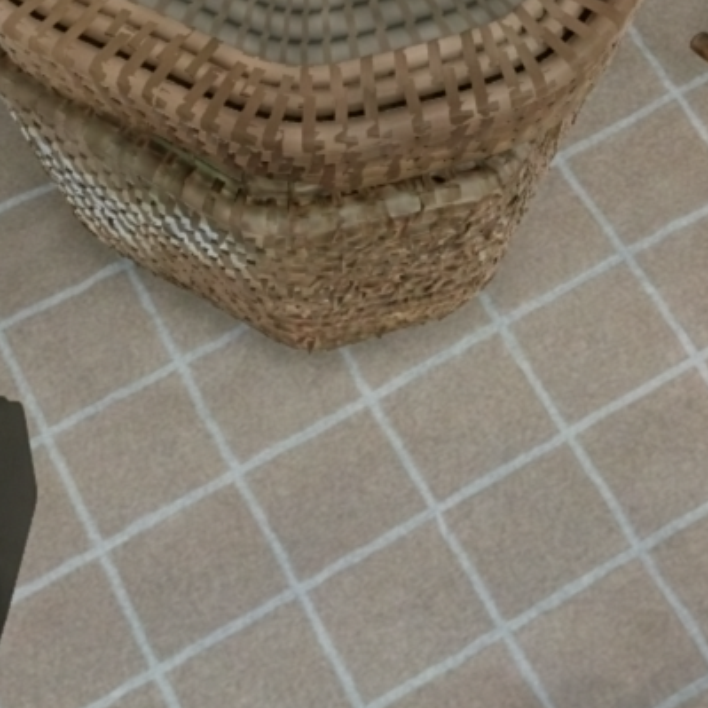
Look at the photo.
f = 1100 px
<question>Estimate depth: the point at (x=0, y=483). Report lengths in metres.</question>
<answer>Roughly 0.087m from the viewpoint.</answer>
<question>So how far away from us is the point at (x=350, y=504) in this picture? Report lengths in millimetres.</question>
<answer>343mm or so.</answer>
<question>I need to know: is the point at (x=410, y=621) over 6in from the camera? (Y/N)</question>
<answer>Y</answer>
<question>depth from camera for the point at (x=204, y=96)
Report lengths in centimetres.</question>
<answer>Looks like 22.1cm.</answer>
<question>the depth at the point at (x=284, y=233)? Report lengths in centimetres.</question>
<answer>Somewhere near 24.3cm.</answer>
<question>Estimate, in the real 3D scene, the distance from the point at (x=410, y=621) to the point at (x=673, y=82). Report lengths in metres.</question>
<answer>Close to 0.199m.</answer>
